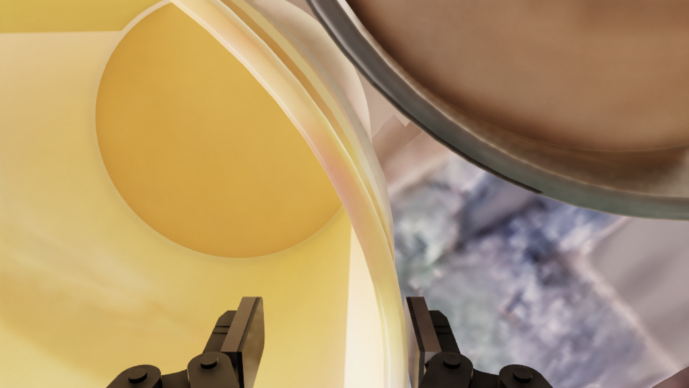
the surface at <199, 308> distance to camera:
492 millimetres
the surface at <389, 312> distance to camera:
164 millimetres
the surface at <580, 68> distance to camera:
211 millimetres
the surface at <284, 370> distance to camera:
366 millimetres
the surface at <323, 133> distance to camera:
148 millimetres
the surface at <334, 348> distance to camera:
326 millimetres
